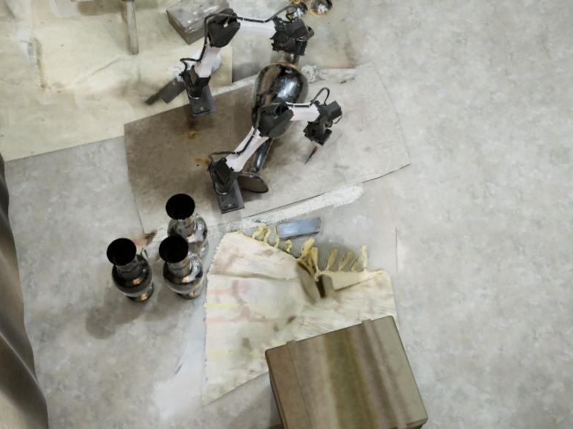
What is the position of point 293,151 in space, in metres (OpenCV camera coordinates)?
(0.029, -0.262, 3.872)

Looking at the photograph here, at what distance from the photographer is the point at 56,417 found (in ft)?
11.287

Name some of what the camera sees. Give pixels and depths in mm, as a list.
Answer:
- dark grey flat rectangle [167, 97]: 3986 mm
- striped floor rug [270, 316]: 3585 mm
- low grey bench [131, 22]: 4018 mm
- dark vase [176, 276]: 3425 mm

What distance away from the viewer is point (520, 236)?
3.708 meters

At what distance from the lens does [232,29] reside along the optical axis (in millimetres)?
3439

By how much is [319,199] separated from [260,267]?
375mm

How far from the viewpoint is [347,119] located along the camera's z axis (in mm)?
3933

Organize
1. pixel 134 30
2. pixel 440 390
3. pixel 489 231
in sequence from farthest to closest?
pixel 134 30, pixel 489 231, pixel 440 390

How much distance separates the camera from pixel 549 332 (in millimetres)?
3544

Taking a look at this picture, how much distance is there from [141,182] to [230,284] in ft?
1.928

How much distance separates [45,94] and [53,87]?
4.4 centimetres

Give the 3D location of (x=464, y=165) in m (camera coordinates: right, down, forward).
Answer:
(0.731, -0.201, 3.842)

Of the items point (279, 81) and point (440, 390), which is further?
point (279, 81)

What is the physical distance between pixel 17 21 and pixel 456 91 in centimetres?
197.8

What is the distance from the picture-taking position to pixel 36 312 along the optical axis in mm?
3610

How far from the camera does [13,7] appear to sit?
13.808 feet

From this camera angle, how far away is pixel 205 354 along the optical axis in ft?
11.566
